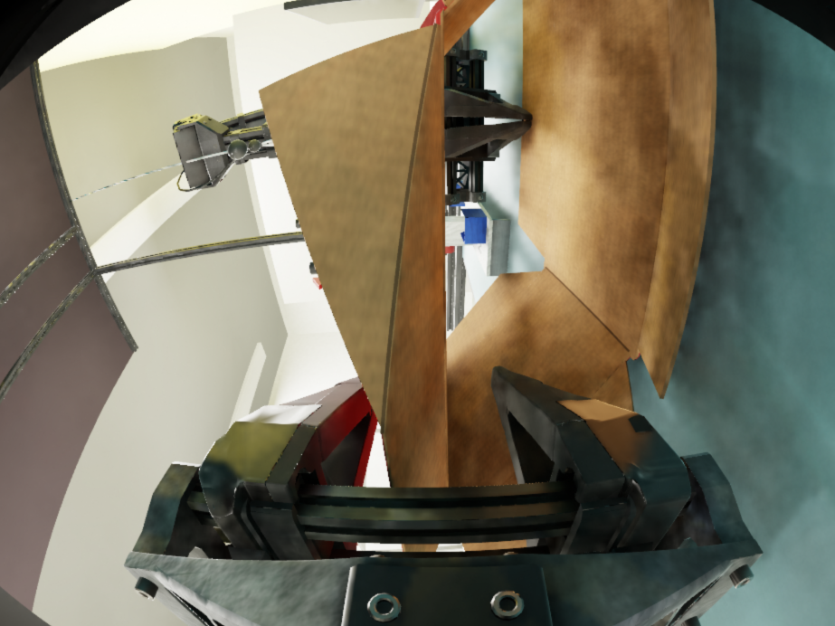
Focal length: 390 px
What's the lateral misalignment of point <533, 369> relative to the jaws? Roughly is fine.
right 5 cm
Along the gripper's pointing direction, would point <547, 46> lie beyond a 5.9 cm advance?
yes
Determine the lateral and vertical displacement of the end effector required to align it with point <532, 277> in the end effector's frame. Roughly is fine.
right 7 cm, up 0 cm
